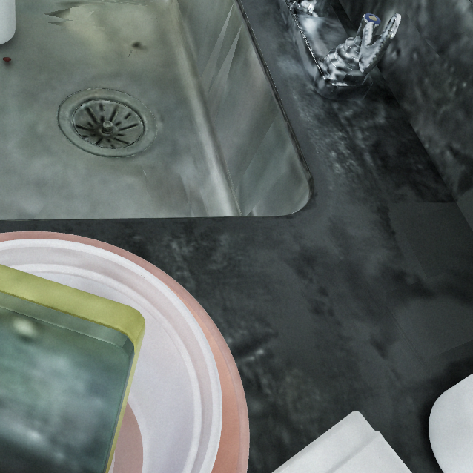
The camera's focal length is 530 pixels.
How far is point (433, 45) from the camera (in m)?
0.456
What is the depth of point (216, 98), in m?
0.597
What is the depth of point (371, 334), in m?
0.345
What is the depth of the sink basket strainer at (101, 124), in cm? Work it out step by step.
True size ≈ 8.0 cm
Endpoints: (73, 124), (141, 124)
Size in pixels = 141 - 73 = 68 px
Distance from the camera = focal length * true size / size in pixels = 530 * 8.0 / 68 = 62.4 cm
